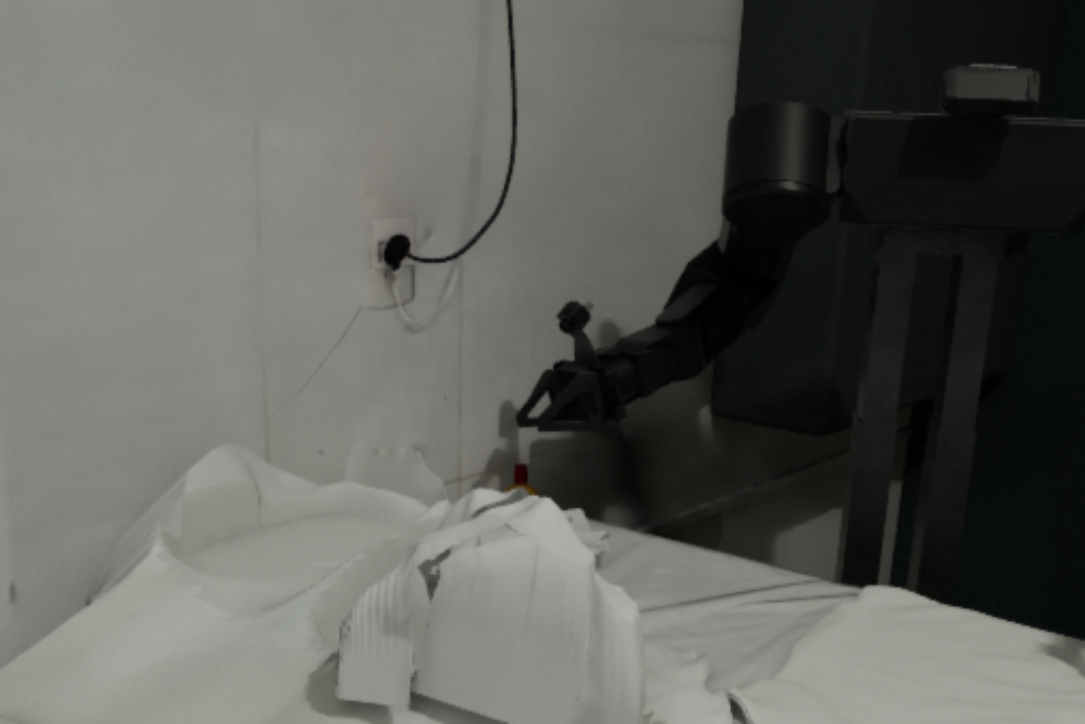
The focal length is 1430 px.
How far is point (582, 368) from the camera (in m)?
1.661
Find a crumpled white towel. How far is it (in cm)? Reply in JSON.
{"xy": [505, 660], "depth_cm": 102.8}
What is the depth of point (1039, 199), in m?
1.518
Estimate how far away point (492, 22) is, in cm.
161.9
